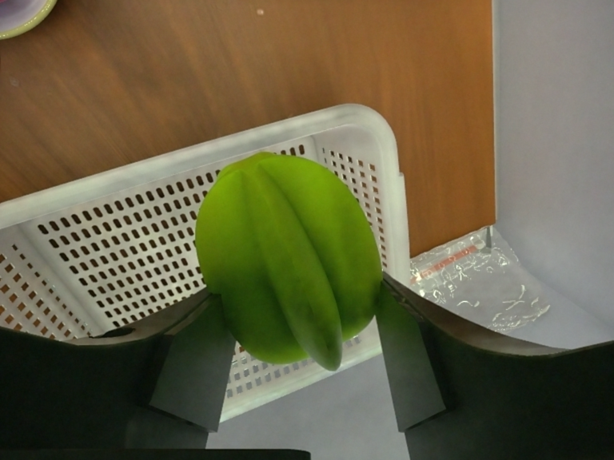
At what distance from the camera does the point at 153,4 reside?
9.48 inches

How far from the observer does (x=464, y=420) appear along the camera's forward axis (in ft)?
0.225

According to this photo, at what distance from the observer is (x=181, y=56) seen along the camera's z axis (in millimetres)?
261

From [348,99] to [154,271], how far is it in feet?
0.880

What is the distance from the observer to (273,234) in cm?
9.3

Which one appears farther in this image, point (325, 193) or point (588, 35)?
point (588, 35)

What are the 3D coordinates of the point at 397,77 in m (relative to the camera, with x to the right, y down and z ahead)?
(0.093, -0.156, 0.323)

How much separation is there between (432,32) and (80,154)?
0.346 meters

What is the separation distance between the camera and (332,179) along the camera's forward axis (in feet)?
0.351

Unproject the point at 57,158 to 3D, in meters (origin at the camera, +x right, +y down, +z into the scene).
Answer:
(-0.212, -0.061, 0.269)

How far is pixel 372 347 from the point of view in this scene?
1.130ft

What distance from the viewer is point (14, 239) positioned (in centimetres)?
27.0

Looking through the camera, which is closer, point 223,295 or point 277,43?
point 223,295

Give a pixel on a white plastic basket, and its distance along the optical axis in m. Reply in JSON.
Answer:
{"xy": [366, 129], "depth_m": 0.226}

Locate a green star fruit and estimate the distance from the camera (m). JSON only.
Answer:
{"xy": [311, 259], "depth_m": 0.103}

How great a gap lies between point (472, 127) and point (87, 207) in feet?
1.373

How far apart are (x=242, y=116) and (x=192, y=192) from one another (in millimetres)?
87

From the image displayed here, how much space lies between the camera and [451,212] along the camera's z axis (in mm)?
433

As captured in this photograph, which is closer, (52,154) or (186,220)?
(52,154)
